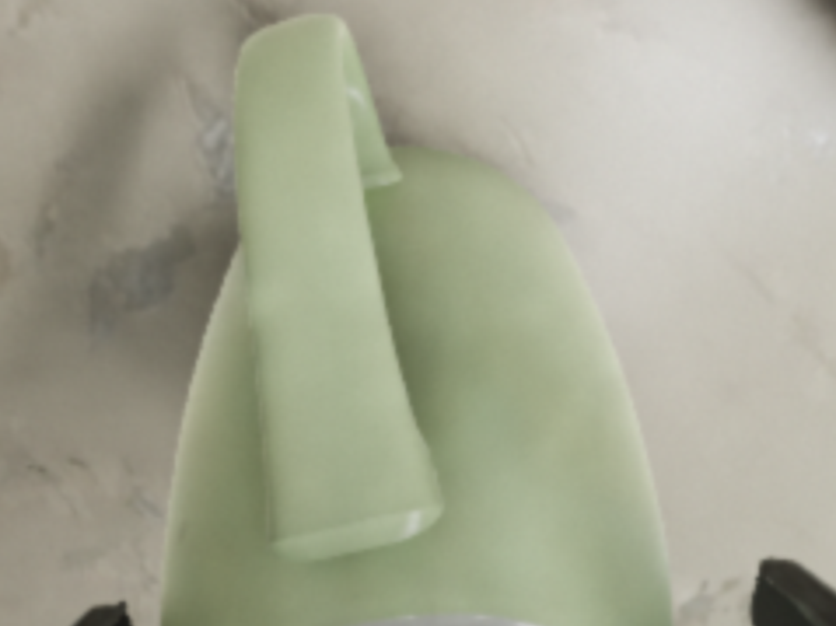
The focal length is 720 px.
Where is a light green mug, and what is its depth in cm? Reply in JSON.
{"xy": [404, 424], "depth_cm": 7.9}
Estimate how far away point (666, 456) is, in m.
0.20
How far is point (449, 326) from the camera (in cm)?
9.9
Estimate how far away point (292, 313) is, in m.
0.08
